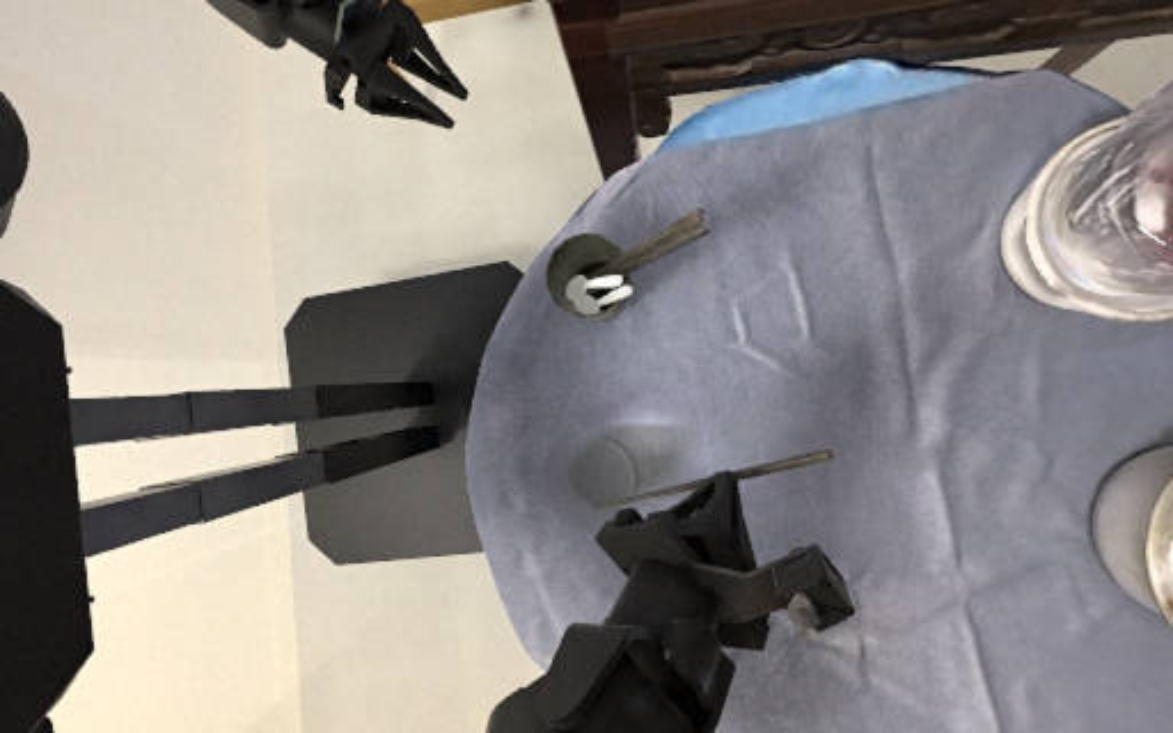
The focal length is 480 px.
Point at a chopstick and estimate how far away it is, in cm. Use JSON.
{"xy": [745, 473], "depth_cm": 34.3}
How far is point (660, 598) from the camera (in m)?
0.263
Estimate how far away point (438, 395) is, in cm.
103.0
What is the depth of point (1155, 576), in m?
0.422
